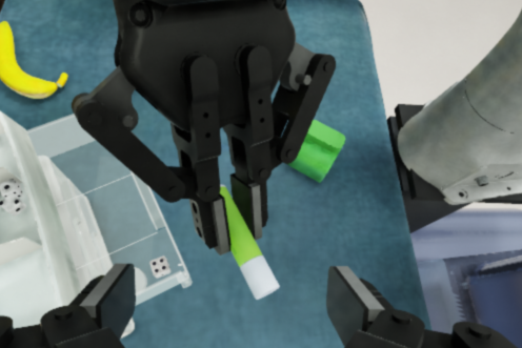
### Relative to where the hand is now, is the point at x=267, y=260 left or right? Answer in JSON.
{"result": "right"}

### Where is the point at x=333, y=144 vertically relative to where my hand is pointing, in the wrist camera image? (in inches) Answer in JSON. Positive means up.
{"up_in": 1.6}

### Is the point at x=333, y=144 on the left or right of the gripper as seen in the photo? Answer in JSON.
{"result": "right"}

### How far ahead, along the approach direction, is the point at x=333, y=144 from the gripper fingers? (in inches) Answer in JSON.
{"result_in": 14.5}

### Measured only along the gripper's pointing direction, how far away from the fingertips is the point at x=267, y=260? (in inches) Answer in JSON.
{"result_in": 12.7}

